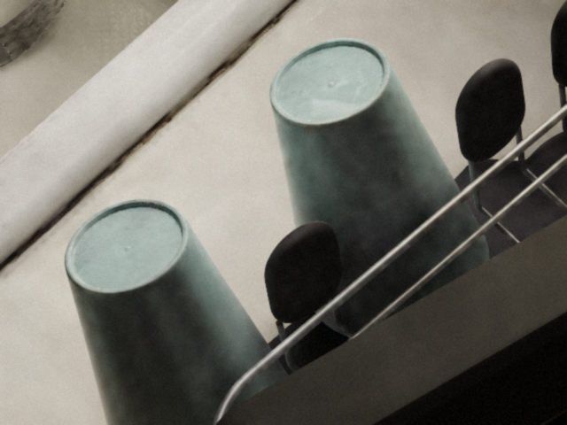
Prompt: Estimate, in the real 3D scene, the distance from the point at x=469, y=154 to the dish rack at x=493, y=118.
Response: Roughly 2.0 cm in a straight line.

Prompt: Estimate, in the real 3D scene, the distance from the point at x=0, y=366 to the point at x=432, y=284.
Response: Roughly 22.4 cm in a straight line.

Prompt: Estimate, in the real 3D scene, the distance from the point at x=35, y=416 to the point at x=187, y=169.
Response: Roughly 15.4 cm in a straight line.

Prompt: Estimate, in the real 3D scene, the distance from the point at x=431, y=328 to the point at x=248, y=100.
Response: Roughly 65.0 cm in a straight line.

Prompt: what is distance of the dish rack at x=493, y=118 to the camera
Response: Approximately 105.0 cm.

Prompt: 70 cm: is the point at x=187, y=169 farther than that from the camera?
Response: Yes

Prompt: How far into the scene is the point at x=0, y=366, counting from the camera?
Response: Somewhere near 112.3 cm.

